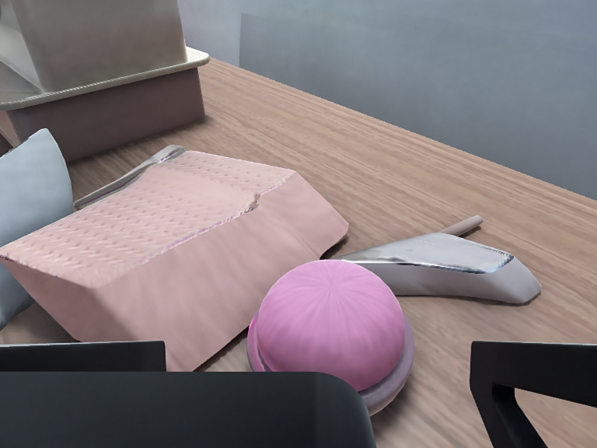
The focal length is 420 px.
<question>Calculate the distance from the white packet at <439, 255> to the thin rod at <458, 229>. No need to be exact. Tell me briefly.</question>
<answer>approx 4 centimeters</answer>
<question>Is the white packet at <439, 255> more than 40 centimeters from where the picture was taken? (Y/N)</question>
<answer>N</answer>
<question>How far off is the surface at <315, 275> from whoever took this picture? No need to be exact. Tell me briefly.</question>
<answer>I'd say 16 centimeters.</answer>
